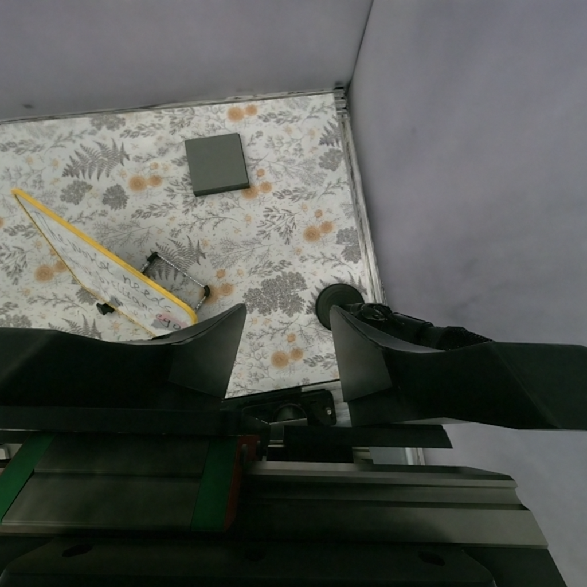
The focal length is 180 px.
How far does the hand need to go straight ahead to be even with the dark grey square block near (214, 165)?
Around 40.0 centimeters.

How far does the hand need to go straight ahead to be even with the whiteboard near (84, 266)?
Around 12.7 centimeters.

How far does the hand need to go straight ahead to be even with the whiteboard stand near (151, 259)?
Around 21.6 centimeters.

How far does the hand need to go straight ahead to be even with point (54, 215)?
Around 13.2 centimeters.

How far does the hand need to go straight ahead to be even with point (170, 235)?
Around 27.3 centimeters.

How far does the hand need to go straight ahead to be even with point (297, 290)?
Around 17.8 centimeters.

Left or right of the claw is the whiteboard near (84, 266)?
Left.

Work out how far left or right the whiteboard stand near (151, 259) is from the claw.
32.1 centimeters to the left.

